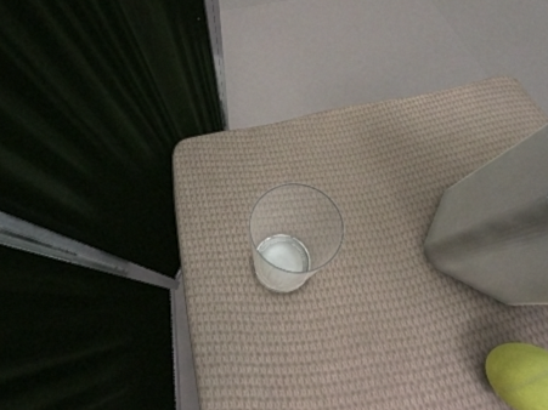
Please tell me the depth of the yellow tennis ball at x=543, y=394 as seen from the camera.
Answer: 24.0cm
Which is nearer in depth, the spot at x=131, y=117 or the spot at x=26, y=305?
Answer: the spot at x=26, y=305
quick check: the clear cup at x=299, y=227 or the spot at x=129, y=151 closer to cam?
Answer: the clear cup at x=299, y=227
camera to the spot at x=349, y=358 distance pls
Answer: 29.3cm
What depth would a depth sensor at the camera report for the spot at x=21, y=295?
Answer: 29.5cm
